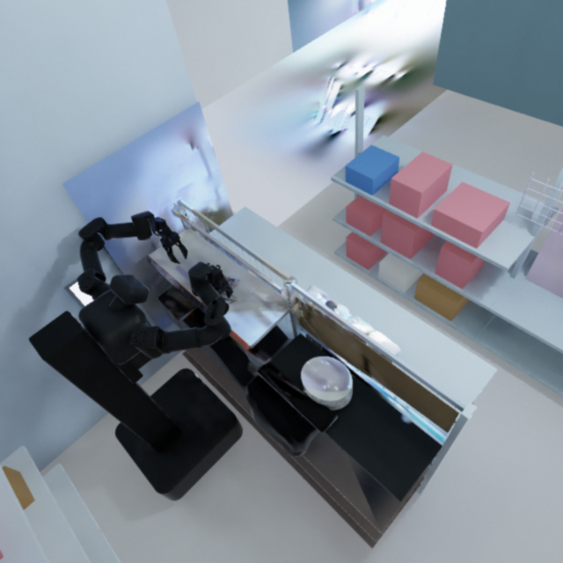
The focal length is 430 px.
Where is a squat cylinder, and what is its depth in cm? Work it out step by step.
Location: (332, 372)
Edges: (301, 378), (351, 378)
Size in the image = 351 - 301 = 50 px
Real size ≈ 23.4 cm
Depth = focal length * real size / size in the image = 430 * 23.4 / 50 = 201.2 cm
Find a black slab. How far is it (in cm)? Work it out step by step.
Location: (321, 418)
Edges: (263, 364), (330, 425)
Size in the image = sqrt((330 - 263)^2 + (425 - 364)^2) = 91 px
Real size ≈ 45.1 cm
Depth = focal length * real size / size in the image = 430 * 45.1 / 91 = 213.1 cm
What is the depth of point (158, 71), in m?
2.080
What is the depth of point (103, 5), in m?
1.766
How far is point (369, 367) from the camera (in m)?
1.964
